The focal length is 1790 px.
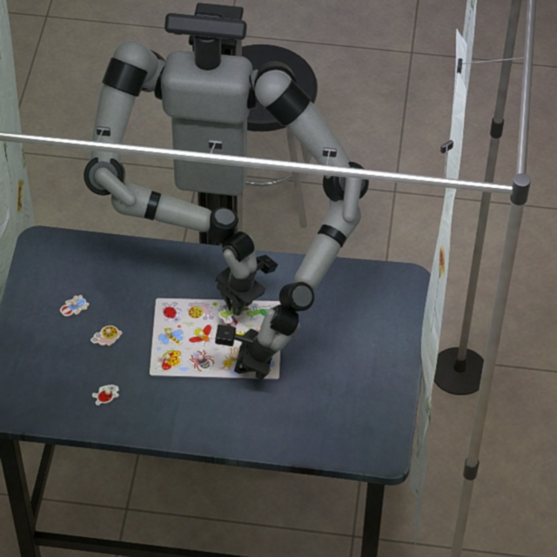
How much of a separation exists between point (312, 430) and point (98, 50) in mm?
2180

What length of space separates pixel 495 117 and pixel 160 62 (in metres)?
0.791

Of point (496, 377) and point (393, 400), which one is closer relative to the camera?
point (393, 400)

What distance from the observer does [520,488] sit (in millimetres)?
4754

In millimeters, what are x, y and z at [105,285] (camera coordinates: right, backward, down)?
(-408, -4221, 15)

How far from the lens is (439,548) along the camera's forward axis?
4639 millimetres

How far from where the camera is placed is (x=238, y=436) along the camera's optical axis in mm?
3962

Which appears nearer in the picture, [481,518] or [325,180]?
[325,180]

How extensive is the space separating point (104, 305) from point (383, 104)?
172.4 centimetres

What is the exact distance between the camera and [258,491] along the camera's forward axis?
15.554 feet

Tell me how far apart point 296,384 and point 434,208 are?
1447 mm

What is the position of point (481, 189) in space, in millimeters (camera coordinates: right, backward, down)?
(335, -2944, -147)

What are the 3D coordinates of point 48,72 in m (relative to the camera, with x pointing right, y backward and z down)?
(-0.734, -5.693, -0.656)

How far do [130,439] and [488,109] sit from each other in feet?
6.970

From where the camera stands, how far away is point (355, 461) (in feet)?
12.873

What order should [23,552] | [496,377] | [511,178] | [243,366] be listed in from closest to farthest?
[243,366]
[23,552]
[496,377]
[511,178]

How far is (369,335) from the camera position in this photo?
13.573 feet

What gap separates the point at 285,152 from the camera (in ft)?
18.012

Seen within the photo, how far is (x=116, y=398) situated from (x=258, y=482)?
2.774 ft

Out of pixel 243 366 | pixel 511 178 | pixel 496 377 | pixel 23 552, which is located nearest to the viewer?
pixel 243 366

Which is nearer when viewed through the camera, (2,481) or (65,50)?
(2,481)

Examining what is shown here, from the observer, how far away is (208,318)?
4159mm

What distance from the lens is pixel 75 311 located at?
13.675 feet
